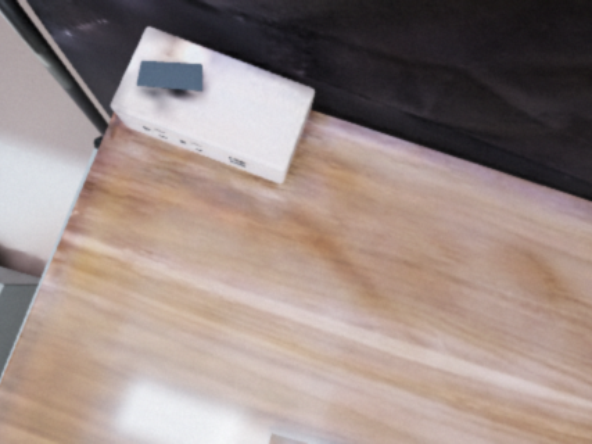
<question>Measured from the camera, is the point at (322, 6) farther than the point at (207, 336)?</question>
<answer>No.</answer>
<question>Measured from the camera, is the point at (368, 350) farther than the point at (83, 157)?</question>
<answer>No.</answer>
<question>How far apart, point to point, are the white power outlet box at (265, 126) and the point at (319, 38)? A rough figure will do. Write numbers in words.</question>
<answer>Eight centimetres.</answer>
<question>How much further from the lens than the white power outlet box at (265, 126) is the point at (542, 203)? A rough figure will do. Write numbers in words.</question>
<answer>Five centimetres.</answer>
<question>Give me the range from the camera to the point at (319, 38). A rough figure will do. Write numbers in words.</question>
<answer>Thirty-five centimetres.</answer>
